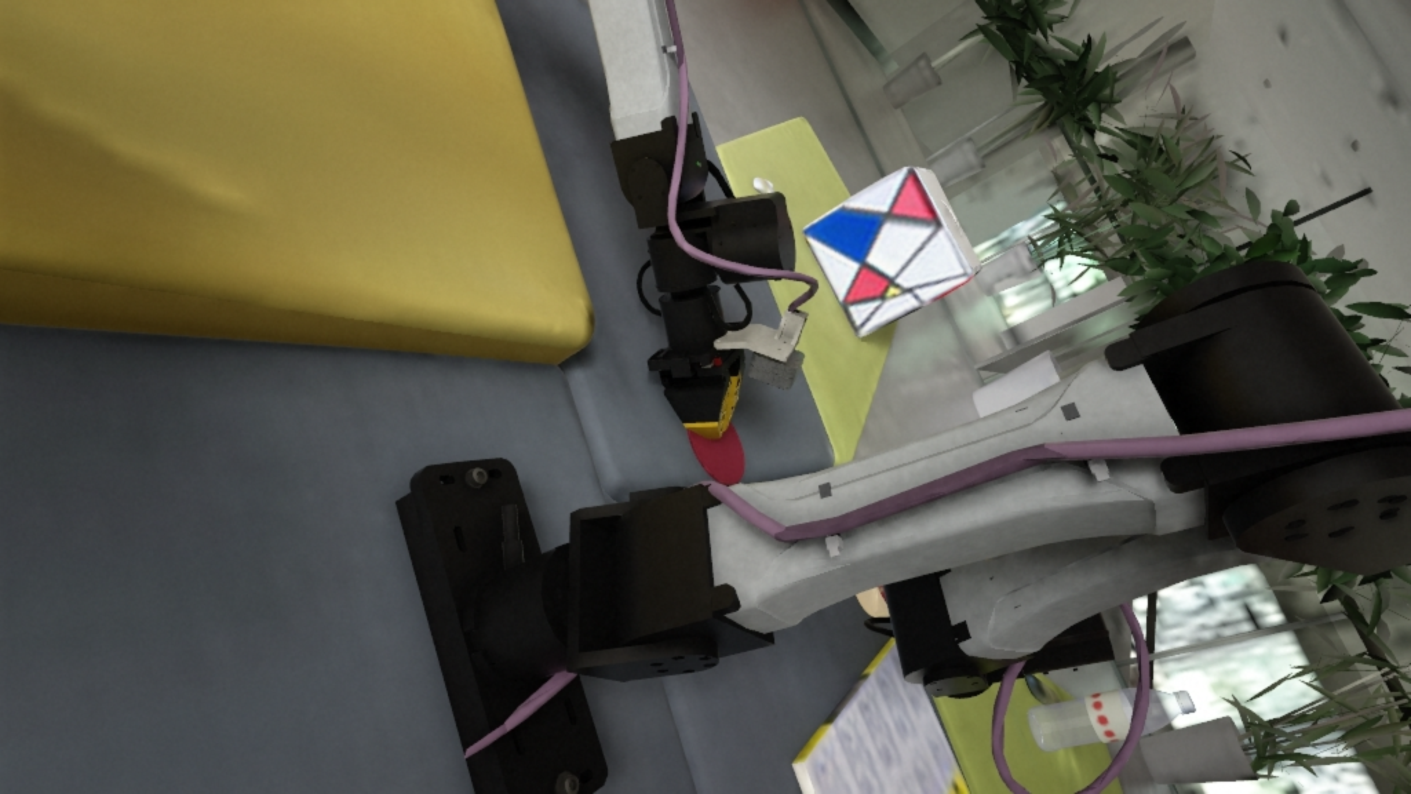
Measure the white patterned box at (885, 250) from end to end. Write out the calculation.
Real size ≈ 24.2 cm
Endpoints: (828, 281), (954, 215)
Size in pixels = √((954 - 828)² + (281 - 215)²) = 142 px
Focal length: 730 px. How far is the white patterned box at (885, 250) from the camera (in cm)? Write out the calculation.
Depth = focal length · real size / size in pixels = 730 · 24.2 / 142 = 124.4 cm
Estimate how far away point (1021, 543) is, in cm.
30.5
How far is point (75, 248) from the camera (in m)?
0.303
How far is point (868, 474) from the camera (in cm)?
31.6
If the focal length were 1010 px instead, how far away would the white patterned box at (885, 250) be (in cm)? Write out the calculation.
Depth = focal length · real size / size in pixels = 1010 · 24.2 / 142 = 172.1 cm
